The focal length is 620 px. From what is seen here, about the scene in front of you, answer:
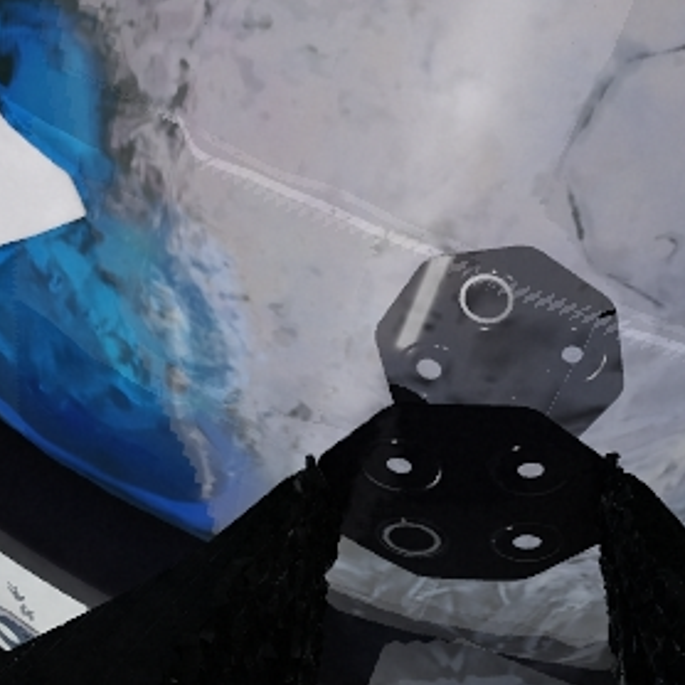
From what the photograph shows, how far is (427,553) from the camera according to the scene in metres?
0.114

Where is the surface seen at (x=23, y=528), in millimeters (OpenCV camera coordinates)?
(-106, 66, 184)

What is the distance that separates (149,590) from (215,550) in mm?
11

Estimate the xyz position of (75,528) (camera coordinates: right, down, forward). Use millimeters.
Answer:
(-90, 65, 191)

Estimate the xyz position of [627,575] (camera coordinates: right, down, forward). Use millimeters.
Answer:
(37, 35, 78)

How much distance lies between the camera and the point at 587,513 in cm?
9.8

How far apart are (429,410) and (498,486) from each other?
0.020 meters

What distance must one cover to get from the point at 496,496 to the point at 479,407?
21 millimetres

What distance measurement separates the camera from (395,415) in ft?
0.303

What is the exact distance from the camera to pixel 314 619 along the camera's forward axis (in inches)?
3.77

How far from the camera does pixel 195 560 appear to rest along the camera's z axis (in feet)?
0.242

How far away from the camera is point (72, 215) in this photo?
5.86 inches

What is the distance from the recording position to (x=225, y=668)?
6.4 cm

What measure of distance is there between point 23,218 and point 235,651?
131 mm

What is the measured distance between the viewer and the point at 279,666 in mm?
89

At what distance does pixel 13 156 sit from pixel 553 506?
0.497ft

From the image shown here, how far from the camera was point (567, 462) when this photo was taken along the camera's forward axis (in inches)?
3.59
